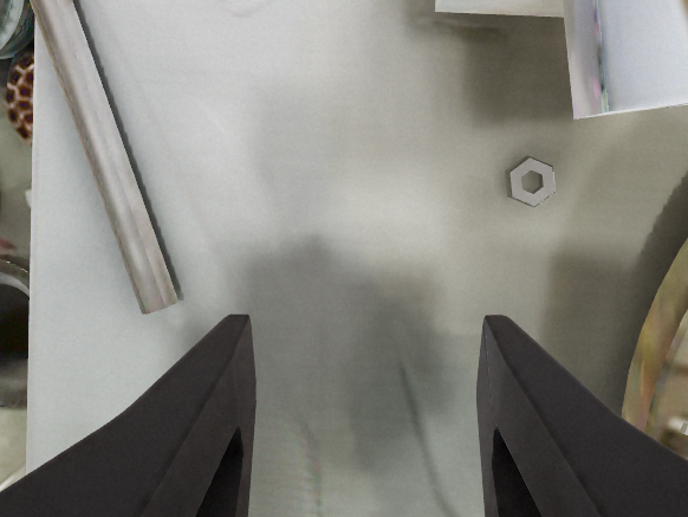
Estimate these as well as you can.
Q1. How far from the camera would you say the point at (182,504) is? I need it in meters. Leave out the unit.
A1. 0.078

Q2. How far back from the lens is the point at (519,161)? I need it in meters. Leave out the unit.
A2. 0.180

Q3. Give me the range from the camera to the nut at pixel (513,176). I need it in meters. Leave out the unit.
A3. 0.178

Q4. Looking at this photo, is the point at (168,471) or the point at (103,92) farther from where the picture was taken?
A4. point at (103,92)

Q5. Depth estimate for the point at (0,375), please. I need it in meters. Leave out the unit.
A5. 1.006

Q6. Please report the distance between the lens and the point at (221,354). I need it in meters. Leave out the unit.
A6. 0.099

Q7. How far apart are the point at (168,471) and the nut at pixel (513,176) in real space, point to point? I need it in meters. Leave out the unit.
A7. 0.120

